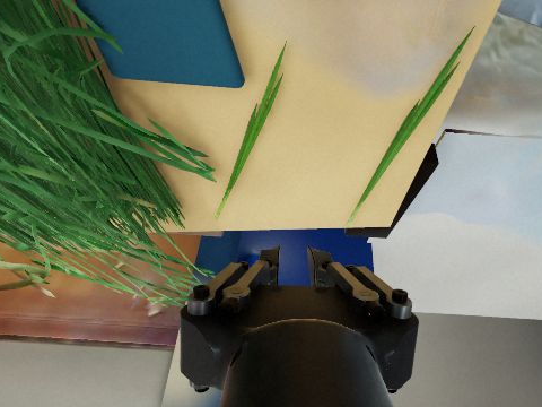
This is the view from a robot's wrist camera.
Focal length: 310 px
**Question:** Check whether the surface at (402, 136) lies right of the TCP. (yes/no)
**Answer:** Yes

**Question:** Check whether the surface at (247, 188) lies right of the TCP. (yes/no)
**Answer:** No

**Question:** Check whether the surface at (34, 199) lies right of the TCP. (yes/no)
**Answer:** No

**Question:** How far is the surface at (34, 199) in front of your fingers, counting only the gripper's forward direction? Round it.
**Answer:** 0.03 meters

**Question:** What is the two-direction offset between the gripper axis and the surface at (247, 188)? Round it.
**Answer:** Left: 0.04 meters / up: 0.04 meters

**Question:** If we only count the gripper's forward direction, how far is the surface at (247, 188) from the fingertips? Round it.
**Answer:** 0.09 meters

